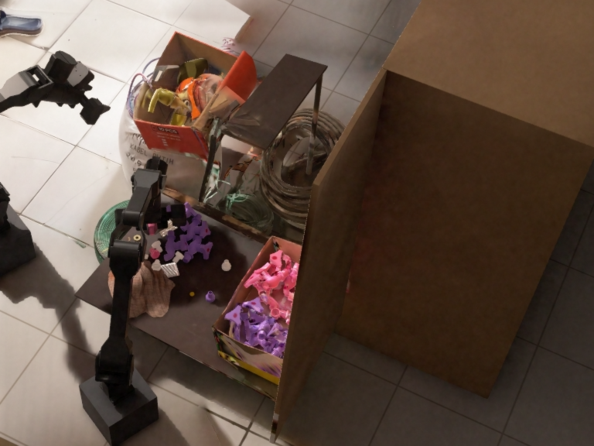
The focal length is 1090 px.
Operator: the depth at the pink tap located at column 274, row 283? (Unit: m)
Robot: approx. 2.75m
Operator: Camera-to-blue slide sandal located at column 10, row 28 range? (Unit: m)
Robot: approx. 3.60m
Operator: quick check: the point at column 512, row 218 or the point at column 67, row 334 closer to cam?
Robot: the point at column 512, row 218
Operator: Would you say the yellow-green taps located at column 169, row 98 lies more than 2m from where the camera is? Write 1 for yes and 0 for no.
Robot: 1
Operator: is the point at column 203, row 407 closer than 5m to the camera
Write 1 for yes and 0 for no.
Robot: 1
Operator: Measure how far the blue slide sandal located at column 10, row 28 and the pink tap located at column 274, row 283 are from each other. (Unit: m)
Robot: approx. 1.46m
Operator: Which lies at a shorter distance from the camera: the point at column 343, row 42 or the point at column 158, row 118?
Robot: the point at column 158, row 118
